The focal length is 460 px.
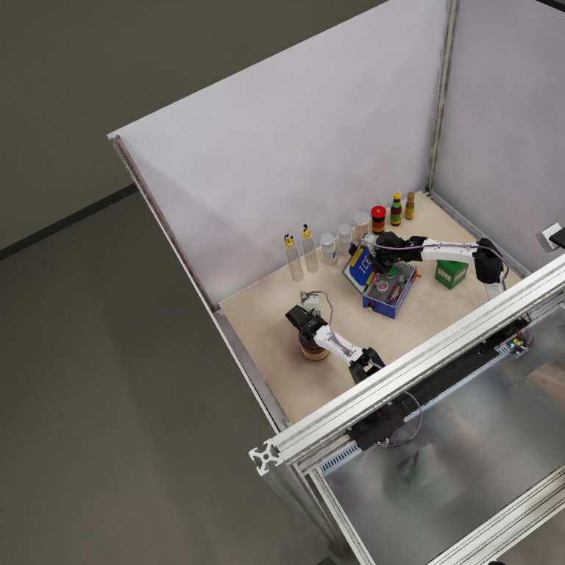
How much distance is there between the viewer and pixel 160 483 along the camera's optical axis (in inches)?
94.98

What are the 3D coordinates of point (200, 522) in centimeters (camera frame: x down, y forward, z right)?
(118.5, 227.6, -40.5)

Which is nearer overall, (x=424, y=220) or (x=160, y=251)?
(x=424, y=220)

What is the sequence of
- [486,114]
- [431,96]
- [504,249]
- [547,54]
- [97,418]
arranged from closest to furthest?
1. [547,54]
2. [486,114]
3. [431,96]
4. [504,249]
5. [97,418]

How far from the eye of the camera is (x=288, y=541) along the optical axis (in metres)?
2.17

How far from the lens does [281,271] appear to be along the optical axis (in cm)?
210.5

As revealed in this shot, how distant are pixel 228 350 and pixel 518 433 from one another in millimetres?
1666

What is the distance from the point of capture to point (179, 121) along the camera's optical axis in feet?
4.56

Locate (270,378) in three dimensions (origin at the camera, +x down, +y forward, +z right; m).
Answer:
(0.379, 1.821, -0.048)

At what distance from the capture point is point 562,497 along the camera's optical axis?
143.7 cm

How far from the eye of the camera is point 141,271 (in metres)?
3.25

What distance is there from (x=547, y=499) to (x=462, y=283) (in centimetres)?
83.0

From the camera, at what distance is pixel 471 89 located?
5.656 feet

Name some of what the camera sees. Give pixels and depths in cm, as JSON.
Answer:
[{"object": "clear bottle", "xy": [310, 249], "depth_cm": 192.8}, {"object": "case", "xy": [369, 298], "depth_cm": 184.9}]

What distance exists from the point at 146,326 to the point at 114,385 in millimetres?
417

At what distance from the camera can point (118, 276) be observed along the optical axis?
10.690 feet

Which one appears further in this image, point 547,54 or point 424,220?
point 424,220

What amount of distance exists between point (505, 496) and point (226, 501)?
136.5 centimetres
